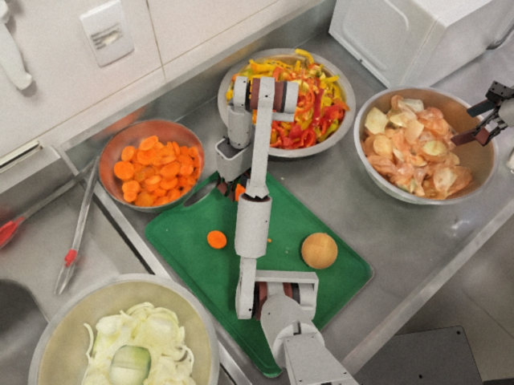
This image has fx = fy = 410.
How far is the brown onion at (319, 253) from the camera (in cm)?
84.3
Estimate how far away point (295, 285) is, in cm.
70.9
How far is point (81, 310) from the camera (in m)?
0.760
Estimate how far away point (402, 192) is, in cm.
84.1
